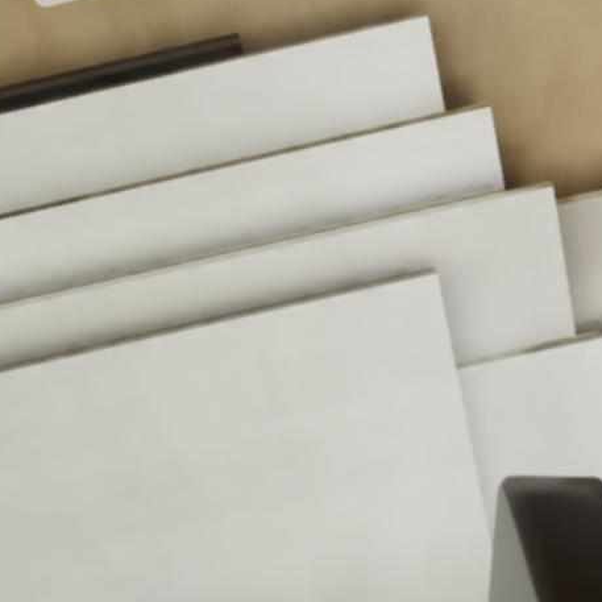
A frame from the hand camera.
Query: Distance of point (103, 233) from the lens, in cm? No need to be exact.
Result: 25 cm
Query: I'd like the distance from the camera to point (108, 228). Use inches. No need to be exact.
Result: 10 in
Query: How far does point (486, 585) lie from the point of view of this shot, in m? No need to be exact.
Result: 0.27 m
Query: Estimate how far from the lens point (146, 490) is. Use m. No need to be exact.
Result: 0.26 m
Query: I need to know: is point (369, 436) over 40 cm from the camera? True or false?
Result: False
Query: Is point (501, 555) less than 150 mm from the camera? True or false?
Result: True
